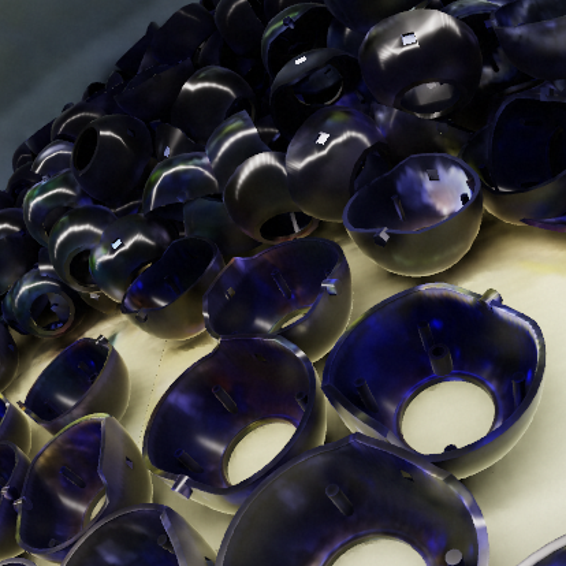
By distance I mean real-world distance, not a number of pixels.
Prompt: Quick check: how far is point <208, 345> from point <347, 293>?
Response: 0.089 meters or so.

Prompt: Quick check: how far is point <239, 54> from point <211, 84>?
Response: 0.059 meters or so.

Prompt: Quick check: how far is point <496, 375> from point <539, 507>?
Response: 0.048 meters or so.

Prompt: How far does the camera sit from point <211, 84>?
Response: Looks like 0.271 meters.

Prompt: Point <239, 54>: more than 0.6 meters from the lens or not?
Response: nope

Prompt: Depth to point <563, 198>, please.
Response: 0.164 meters from the camera.

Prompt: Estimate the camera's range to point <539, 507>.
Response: 0.100 meters, roughly.

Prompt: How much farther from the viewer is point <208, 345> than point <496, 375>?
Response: It's 0.100 meters deeper.

